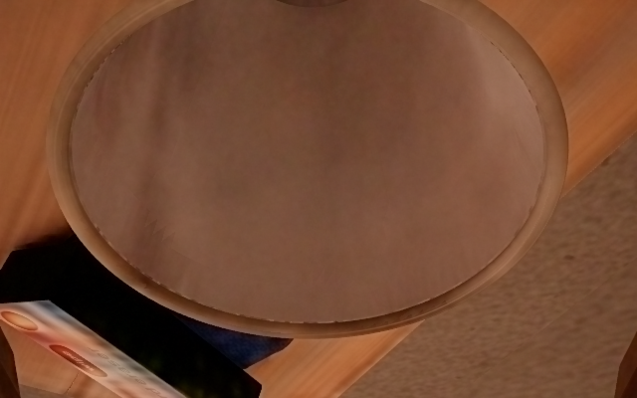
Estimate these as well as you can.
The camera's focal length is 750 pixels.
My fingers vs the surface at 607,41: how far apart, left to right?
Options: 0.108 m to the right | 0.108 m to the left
0.108 m to the right
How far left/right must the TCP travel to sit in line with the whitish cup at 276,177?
0.012 m to the left
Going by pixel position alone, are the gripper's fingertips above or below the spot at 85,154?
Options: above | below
below
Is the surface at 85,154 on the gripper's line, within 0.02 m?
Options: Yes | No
No
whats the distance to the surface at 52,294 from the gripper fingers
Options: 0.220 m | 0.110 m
0.220 m
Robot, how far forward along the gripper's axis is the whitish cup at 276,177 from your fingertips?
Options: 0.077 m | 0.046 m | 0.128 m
0.077 m
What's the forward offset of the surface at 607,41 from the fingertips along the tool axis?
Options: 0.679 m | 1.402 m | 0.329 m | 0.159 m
0.159 m
